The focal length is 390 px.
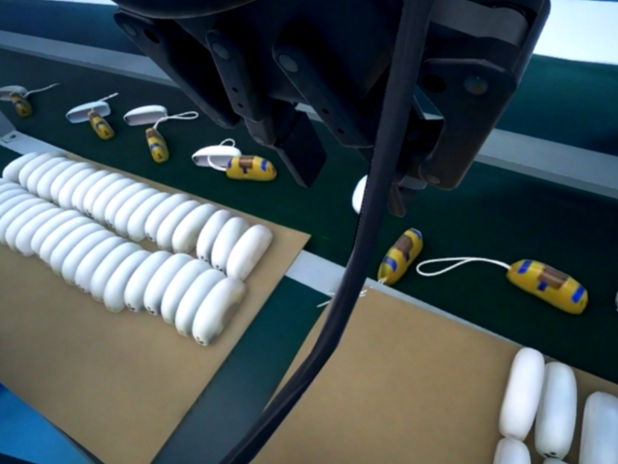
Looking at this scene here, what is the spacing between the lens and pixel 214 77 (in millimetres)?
173

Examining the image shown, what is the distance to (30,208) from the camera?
0.678 m

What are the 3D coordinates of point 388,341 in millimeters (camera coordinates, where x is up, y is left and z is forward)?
(-131, -96, 459)

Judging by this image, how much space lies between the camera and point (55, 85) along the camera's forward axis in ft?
3.720

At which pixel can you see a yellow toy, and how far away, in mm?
(393,262), 514 mm

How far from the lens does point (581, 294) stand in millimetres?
444

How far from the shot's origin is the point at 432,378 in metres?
0.422

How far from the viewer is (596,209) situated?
559mm

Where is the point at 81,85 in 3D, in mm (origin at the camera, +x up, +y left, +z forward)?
(401, 619, 1110)

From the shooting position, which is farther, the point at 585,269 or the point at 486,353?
the point at 585,269

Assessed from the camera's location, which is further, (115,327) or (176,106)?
(176,106)

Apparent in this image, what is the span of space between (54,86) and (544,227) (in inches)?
49.77

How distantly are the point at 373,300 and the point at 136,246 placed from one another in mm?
363

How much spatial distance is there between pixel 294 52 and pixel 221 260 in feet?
1.561

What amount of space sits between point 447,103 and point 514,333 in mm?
453

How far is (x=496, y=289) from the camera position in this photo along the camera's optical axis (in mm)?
501

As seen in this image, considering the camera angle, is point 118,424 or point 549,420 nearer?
point 549,420

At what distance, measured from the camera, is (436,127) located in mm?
132
